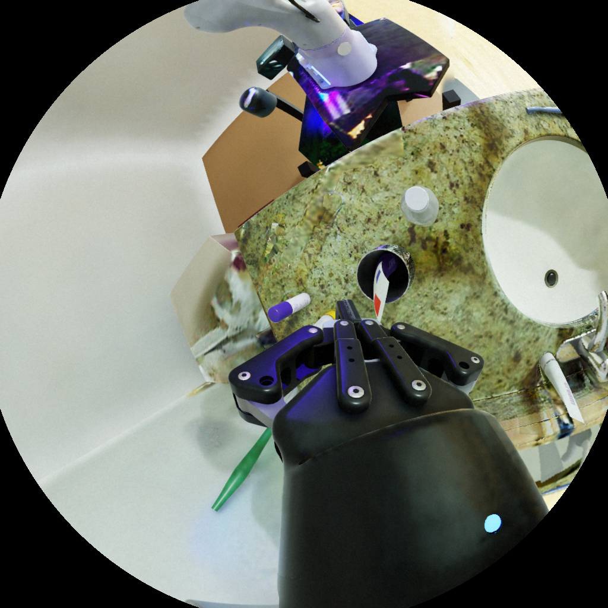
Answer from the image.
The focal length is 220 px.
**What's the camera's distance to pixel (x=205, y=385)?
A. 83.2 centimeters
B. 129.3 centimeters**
B.

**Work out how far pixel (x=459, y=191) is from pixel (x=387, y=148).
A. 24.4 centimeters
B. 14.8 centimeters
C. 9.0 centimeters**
B.

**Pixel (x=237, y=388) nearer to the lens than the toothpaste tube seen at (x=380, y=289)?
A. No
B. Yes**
B.

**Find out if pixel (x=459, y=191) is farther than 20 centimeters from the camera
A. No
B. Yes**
B.

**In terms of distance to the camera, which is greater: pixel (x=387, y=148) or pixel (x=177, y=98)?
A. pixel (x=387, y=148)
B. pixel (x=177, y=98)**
B.

